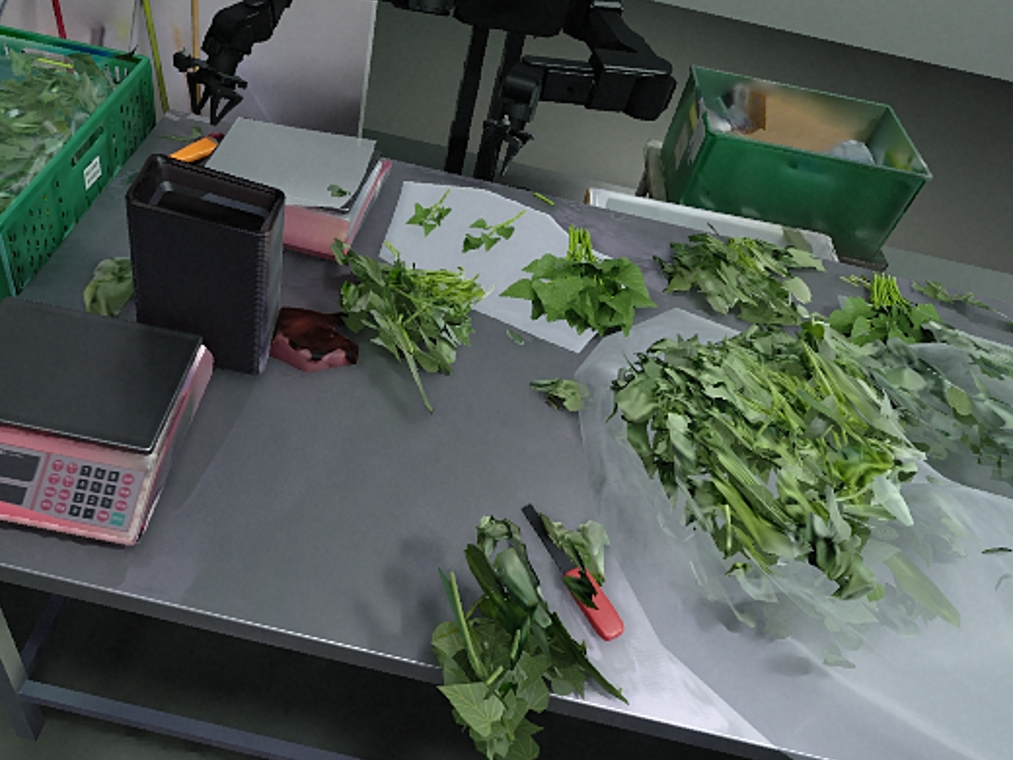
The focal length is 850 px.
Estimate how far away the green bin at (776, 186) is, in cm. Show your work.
Physical span ≈ 69.5 cm
Edge pixels: (671, 122), (917, 194)
Apparent span = √((917 - 671)² + (194 - 122)²) = 256 px
Depth = focal length × physical span / apparent span = 850 × 69.5 / 256 = 230.8 cm
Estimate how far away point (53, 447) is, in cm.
108.6
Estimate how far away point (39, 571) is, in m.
1.053
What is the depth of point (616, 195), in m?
2.218
